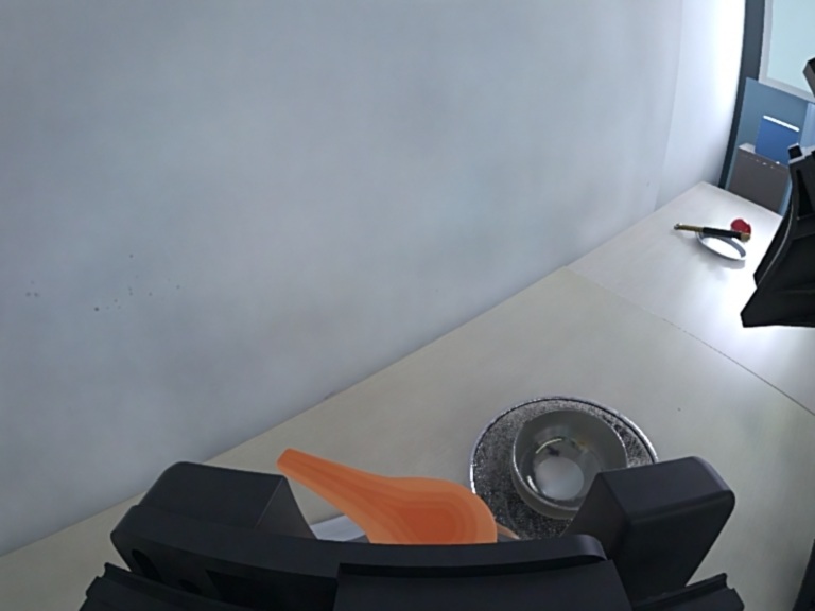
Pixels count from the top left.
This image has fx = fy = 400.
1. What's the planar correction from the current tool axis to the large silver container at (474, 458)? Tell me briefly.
Move 0.052m to the right and 0.145m down.
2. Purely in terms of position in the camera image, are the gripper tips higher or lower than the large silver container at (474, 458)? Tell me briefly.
The gripper tips are lower in the camera image.
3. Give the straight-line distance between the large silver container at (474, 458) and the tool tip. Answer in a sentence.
The Euclidean distance from the gripper fingertips to the large silver container is 0.274m.
